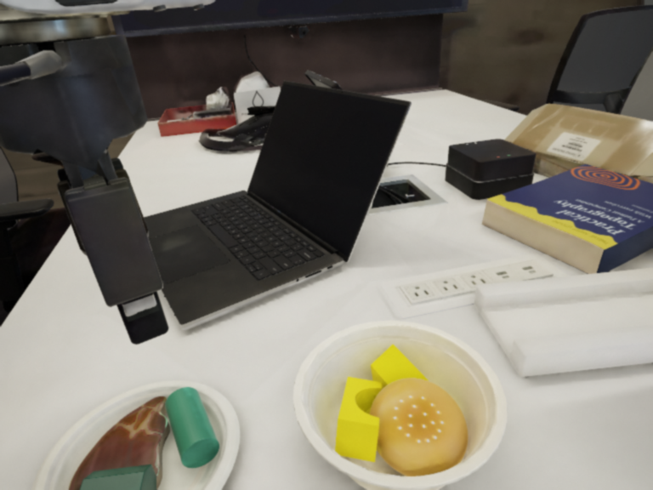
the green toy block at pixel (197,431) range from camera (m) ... 0.321
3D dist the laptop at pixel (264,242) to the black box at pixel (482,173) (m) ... 0.394
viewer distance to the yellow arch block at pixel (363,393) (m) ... 0.337
